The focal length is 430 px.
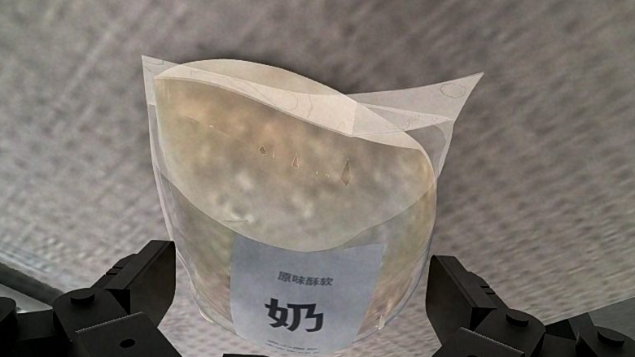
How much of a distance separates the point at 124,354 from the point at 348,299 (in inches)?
3.03

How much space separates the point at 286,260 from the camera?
0.399 ft

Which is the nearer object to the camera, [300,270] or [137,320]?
[137,320]

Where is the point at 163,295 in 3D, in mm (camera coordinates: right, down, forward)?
(-48, 36, 134)

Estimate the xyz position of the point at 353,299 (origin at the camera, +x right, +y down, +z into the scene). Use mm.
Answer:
(11, 39, 138)

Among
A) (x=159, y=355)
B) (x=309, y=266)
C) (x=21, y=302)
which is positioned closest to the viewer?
(x=159, y=355)

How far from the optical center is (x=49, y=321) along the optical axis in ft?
0.323

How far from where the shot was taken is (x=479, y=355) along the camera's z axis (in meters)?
0.080

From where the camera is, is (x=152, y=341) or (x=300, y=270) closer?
(x=152, y=341)

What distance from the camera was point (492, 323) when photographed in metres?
0.101

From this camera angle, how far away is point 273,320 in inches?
5.63

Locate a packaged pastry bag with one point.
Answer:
[265, 211]

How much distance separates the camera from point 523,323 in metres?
0.100

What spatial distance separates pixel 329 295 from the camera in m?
0.132

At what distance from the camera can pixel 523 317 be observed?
3.99 inches

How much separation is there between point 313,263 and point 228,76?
5.7 cm

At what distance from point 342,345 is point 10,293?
0.582 feet
